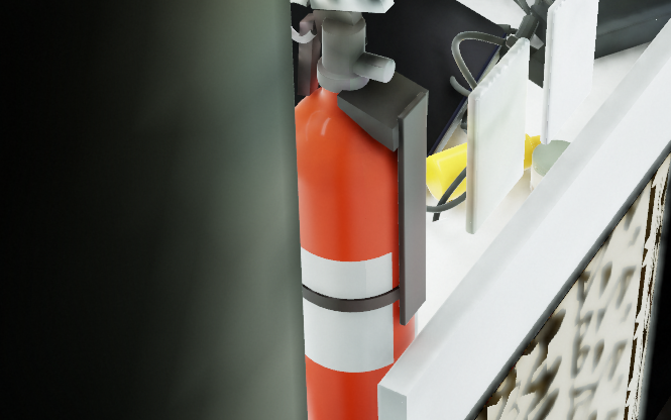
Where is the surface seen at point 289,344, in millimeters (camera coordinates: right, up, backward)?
(-27, -79, -1010)

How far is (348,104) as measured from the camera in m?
1.016

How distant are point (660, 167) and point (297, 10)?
33.5cm

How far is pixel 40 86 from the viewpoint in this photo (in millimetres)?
694

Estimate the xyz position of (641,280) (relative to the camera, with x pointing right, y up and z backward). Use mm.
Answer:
(277, -64, -1567)

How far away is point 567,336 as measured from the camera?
139.9 cm

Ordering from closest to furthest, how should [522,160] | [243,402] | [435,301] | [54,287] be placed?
[54,287] → [243,402] → [522,160] → [435,301]

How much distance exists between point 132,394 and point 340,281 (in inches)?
10.24

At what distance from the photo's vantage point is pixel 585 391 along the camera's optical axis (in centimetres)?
150.6

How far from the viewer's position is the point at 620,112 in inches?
51.91

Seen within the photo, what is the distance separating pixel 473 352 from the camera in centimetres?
120.0

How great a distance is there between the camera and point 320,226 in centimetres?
106.5

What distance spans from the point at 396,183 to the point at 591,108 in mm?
474

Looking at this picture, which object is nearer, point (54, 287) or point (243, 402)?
point (54, 287)

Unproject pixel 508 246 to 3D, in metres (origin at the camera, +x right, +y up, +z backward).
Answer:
(0.121, -0.026, -1.214)

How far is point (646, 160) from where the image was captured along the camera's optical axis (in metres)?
1.408

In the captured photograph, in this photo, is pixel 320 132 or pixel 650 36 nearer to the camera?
pixel 320 132

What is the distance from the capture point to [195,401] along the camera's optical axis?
0.923m

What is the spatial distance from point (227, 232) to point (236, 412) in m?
0.136

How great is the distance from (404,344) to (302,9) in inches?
16.29

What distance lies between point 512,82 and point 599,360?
492 millimetres

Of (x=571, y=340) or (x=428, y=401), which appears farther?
(x=571, y=340)

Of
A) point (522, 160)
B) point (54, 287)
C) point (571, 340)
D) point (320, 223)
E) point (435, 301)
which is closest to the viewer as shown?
point (54, 287)
